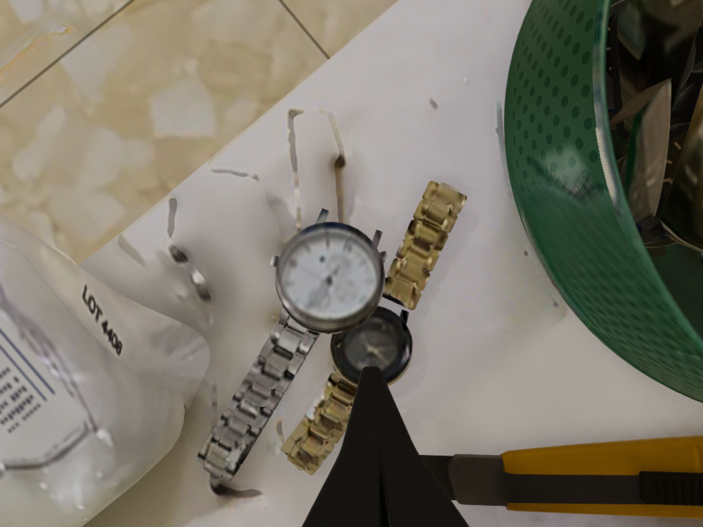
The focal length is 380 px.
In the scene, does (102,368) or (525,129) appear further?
(525,129)

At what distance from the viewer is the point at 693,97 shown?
0.475 ft

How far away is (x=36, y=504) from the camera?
0.112 metres

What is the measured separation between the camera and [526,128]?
0.455 ft

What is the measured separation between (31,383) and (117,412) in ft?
0.083

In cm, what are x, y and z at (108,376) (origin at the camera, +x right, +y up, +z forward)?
(-7.6, -3.5, 11.9)

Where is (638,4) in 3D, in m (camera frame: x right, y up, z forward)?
(0.090, 0.081, 0.120)

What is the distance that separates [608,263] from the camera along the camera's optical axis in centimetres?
11.5

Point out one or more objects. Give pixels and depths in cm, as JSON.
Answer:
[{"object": "yellow utility knife", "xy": [537, 481], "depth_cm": 14.2}, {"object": "silver bracelet watch", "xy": [329, 268], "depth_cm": 13.6}]

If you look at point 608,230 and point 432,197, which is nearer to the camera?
point 608,230

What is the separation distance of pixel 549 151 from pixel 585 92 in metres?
0.022

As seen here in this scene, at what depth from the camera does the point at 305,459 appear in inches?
5.87

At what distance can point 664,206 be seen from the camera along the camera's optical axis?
12.0 centimetres

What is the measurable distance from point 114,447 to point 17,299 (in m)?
0.053

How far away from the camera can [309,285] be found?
136mm

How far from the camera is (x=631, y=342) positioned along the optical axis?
13.2 centimetres

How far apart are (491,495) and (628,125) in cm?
14.1
